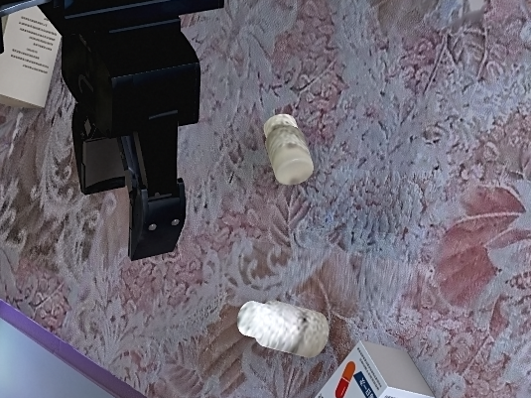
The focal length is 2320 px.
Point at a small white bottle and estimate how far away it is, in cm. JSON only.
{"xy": [272, 327], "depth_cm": 143.8}
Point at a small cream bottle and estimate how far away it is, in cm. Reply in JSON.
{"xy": [285, 129], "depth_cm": 151.6}
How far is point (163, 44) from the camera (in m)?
1.297
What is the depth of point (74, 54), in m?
1.324
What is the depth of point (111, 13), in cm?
127.1
